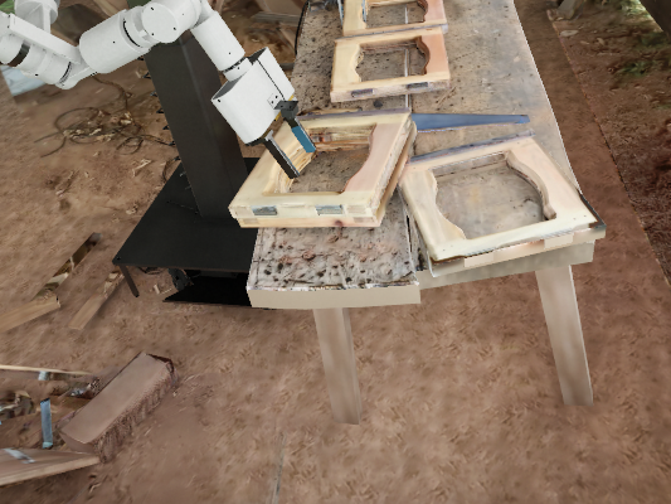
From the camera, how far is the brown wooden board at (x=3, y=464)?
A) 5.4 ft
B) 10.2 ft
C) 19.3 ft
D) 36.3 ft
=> A
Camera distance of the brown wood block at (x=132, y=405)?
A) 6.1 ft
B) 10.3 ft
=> A
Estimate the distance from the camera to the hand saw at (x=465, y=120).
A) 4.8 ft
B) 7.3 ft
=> A
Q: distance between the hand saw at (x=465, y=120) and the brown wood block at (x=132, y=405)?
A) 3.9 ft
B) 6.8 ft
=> A
